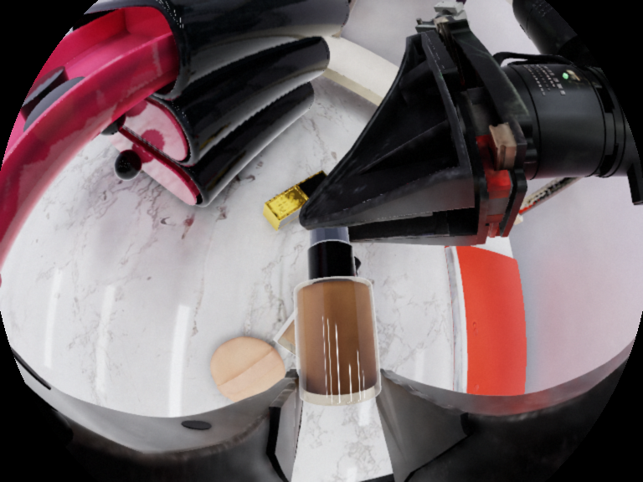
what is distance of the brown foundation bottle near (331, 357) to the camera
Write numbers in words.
seventy-six millimetres
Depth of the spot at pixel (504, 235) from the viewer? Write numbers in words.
eighty-one millimetres
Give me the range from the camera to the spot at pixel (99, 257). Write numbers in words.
one hundred forty-five millimetres
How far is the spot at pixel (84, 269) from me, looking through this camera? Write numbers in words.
one hundred thirty-five millimetres
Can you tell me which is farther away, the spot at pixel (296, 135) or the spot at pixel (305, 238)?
the spot at pixel (296, 135)
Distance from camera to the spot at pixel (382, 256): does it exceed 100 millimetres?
yes
